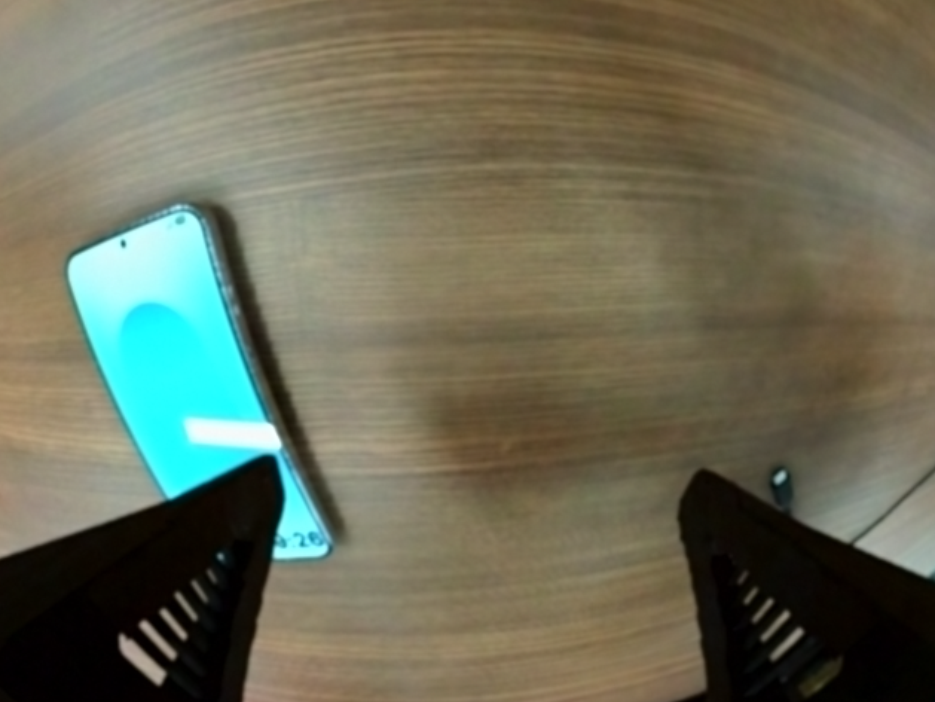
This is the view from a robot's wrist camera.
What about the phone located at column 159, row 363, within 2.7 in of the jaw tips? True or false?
False.
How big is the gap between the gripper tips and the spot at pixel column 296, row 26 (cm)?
Roughly 14.1 cm.
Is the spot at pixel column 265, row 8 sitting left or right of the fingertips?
Left.
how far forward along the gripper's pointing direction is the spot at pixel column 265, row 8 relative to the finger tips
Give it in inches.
Roughly 2.3 in.
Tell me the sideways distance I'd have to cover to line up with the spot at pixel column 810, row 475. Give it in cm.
Right by 19.0 cm.
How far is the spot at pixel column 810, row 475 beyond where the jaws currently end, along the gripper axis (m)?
Roughly 0.081 m.
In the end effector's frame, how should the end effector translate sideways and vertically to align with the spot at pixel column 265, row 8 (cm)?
Left by 6.8 cm; up by 12.2 cm.
